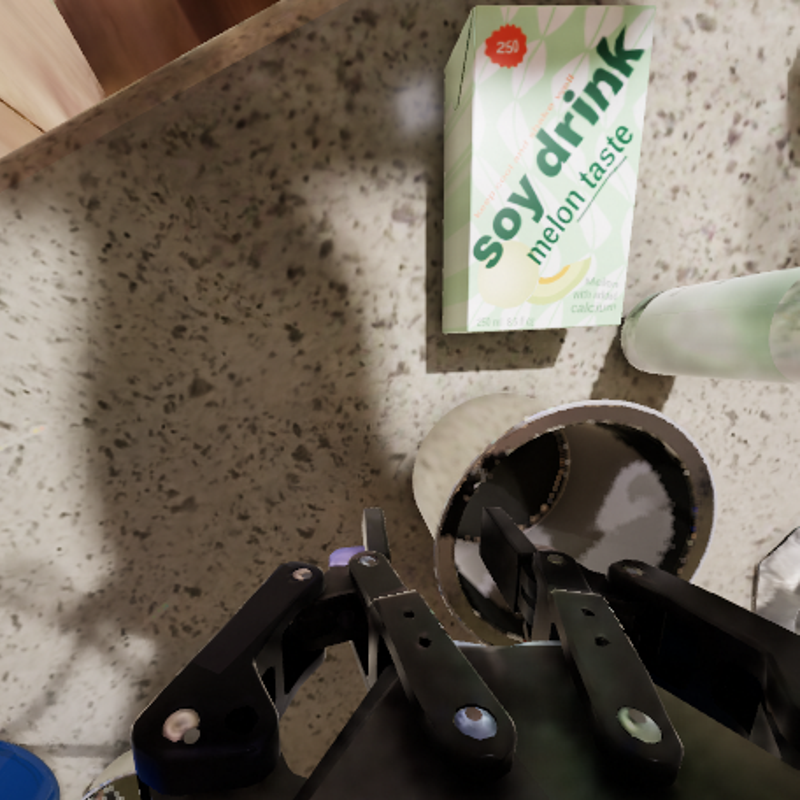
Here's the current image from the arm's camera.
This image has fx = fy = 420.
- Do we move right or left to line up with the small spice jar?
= right
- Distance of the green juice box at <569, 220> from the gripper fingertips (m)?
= 0.132
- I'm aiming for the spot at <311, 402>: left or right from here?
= left
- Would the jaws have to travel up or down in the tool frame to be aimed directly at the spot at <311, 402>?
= up
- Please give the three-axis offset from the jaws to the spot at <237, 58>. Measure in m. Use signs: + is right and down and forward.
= [-0.078, -0.184, +0.061]
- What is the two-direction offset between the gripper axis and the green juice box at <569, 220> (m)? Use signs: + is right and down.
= [+0.054, -0.117]
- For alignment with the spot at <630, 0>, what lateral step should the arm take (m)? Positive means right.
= +0.088
